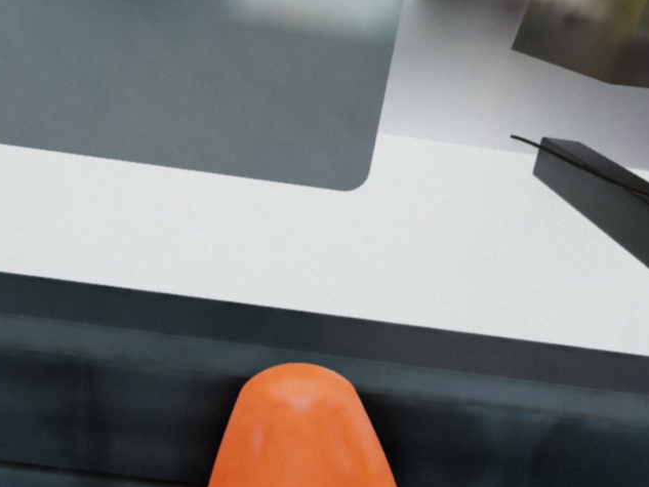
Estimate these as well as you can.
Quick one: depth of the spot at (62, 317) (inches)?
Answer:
I'd say 4.6 inches.
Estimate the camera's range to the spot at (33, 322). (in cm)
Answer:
The camera is 11.3 centimeters from the spot at (33, 322).
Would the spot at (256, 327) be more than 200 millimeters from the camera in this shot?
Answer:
No.
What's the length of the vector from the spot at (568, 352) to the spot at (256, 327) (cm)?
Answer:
roughly 5.9 centimeters
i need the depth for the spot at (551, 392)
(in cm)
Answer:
I'd estimate 12.3 centimeters.
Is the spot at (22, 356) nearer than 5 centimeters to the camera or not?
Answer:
No.
